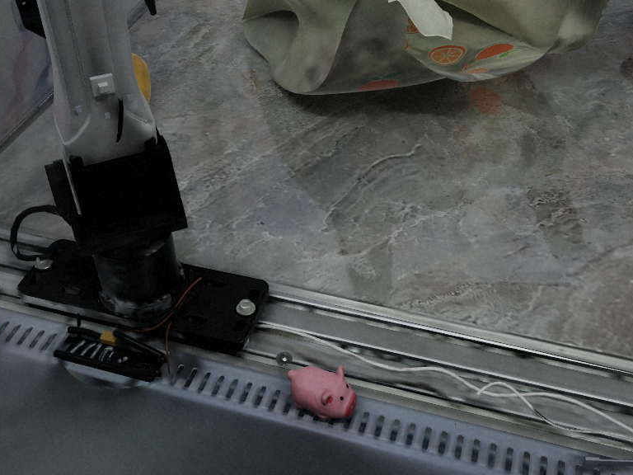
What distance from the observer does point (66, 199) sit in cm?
52.2

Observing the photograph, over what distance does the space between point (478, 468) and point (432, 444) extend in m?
0.034

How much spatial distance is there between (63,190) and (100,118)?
0.074m

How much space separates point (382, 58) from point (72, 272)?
13.79 inches

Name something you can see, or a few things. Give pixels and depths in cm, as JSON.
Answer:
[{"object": "pink pig toy", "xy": [312, 387], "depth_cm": 51.3}]

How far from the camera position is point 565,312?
0.603m

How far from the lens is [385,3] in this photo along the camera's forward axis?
66.0 centimetres

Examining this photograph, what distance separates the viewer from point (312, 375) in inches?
20.45

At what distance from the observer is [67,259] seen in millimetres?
627

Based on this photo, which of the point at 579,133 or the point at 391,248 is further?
the point at 579,133

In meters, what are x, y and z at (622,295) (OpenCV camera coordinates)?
(0.248, 0.047, 0.616)

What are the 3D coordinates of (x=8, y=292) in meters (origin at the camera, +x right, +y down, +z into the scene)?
(-0.260, 0.046, 0.620)

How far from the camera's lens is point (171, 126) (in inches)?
31.63

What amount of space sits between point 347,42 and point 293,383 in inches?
13.22

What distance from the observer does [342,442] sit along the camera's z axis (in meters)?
0.510

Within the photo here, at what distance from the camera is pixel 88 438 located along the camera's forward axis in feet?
1.677

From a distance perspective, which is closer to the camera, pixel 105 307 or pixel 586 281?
pixel 105 307

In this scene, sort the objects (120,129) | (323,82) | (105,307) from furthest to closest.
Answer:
(323,82)
(105,307)
(120,129)
